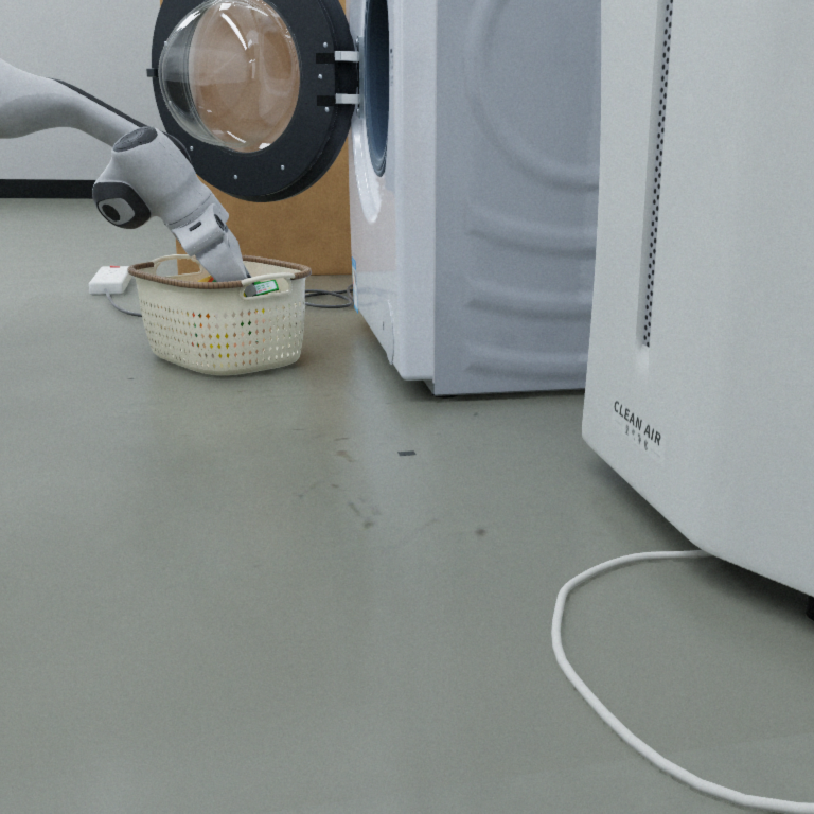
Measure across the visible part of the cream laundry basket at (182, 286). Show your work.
True span ≈ 26.6 cm
Edges: (142, 313), (305, 316)
Span in pixels = √((305 - 142)² + (316 - 313)²) = 163 px
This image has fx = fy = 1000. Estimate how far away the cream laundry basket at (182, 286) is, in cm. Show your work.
Distance from the camera = focal length × true span / span in pixels = 1000 × 26.6 / 163 = 163.2 cm
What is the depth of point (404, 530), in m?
1.02
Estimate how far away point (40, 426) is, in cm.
130.6
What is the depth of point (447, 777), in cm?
64.2
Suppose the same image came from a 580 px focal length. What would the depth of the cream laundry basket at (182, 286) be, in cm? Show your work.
Distance from the camera = focal length × true span / span in pixels = 580 × 26.6 / 163 = 94.7 cm
